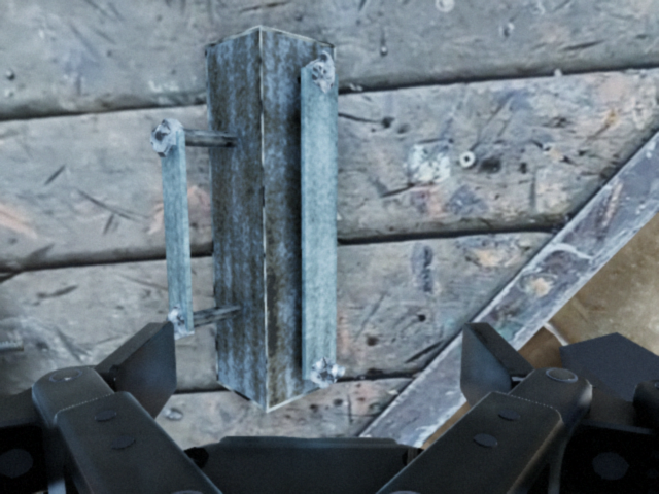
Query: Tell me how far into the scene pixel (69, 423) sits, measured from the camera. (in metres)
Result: Roughly 0.069 m from the viewpoint.
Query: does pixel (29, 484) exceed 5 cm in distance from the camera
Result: yep
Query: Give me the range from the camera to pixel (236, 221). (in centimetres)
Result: Pixel (236, 221) sits about 22.8 cm away.
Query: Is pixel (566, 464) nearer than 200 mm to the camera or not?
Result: yep
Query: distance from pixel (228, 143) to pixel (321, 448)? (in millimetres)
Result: roughly 171 mm
